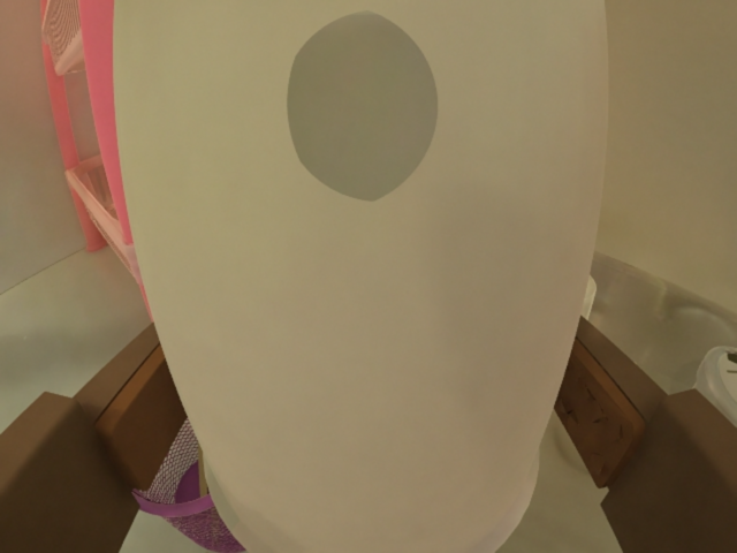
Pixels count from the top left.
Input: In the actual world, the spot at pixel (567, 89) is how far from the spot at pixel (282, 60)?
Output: 1.6 cm
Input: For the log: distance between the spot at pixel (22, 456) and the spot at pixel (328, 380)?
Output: 3.3 cm
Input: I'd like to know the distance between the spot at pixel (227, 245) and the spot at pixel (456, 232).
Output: 1.3 cm
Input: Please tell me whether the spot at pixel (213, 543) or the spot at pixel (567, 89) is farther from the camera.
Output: the spot at pixel (213, 543)
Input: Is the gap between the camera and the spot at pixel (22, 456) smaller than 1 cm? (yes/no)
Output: no
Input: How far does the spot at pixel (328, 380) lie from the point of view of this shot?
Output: 2.3 cm
